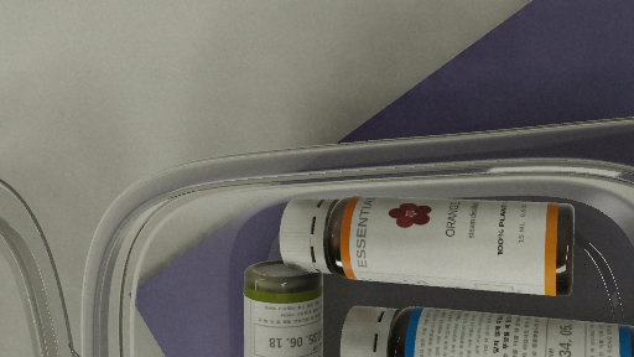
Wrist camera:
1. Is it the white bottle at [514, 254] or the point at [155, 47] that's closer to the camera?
the white bottle at [514, 254]
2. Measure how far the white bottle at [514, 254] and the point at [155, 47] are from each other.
around 0.135 m
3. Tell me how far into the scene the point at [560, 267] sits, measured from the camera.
around 0.167 m
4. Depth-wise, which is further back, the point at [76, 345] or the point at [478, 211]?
the point at [76, 345]
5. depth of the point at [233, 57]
around 0.221 m
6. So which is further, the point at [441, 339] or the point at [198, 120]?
the point at [198, 120]
